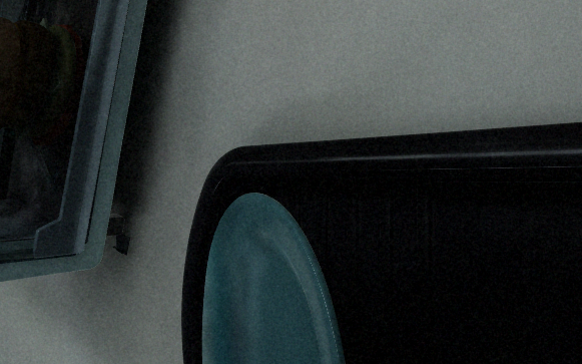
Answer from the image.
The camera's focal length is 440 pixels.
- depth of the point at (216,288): 17.7 cm
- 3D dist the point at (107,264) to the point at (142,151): 9.6 cm
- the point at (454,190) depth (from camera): 17.2 cm
